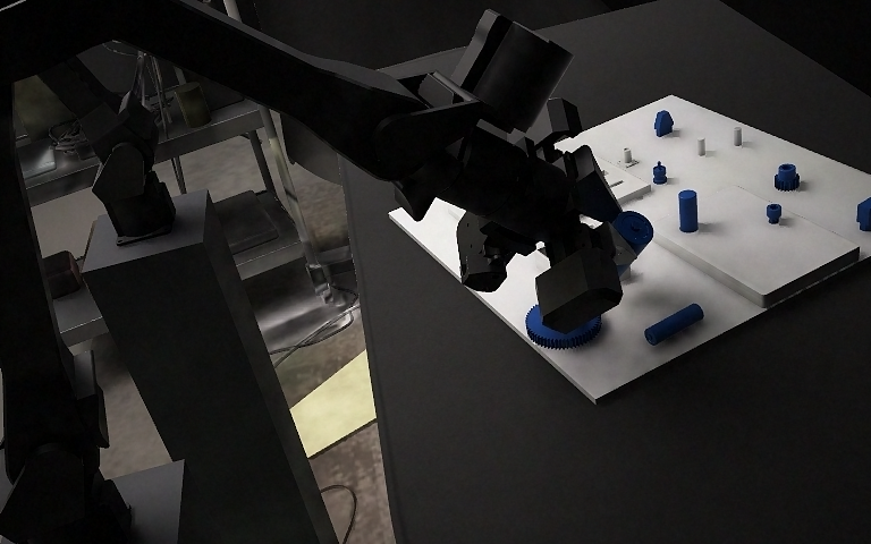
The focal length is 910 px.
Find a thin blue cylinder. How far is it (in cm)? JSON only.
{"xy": [668, 323], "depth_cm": 72.3}
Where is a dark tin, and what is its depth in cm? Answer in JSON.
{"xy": [196, 105], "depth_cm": 213.1}
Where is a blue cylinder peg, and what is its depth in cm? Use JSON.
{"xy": [690, 213], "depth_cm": 81.4}
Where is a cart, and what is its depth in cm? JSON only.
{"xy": [284, 247], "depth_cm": 234.5}
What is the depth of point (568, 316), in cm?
64.9
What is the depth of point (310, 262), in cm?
238.5
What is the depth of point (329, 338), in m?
2.346
